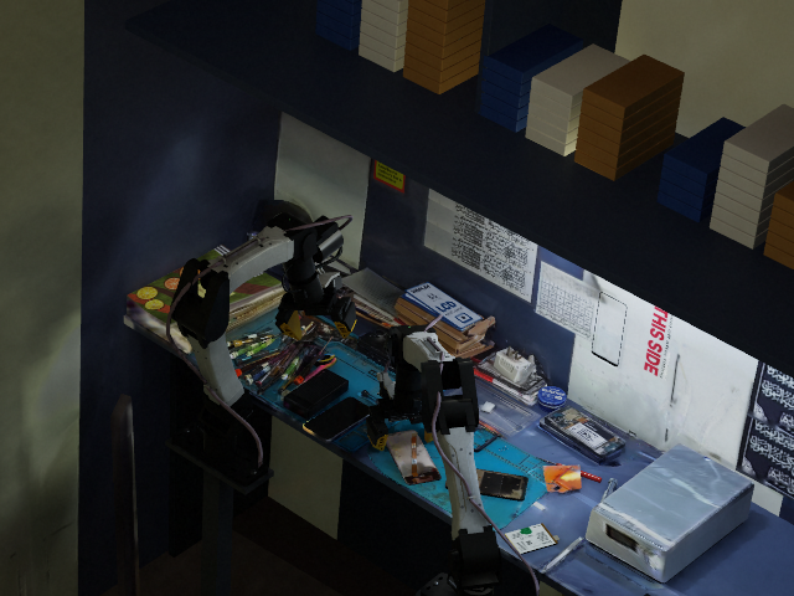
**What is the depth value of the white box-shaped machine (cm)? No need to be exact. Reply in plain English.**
About 412 centimetres from the camera.

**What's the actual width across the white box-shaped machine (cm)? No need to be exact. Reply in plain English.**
19 centimetres

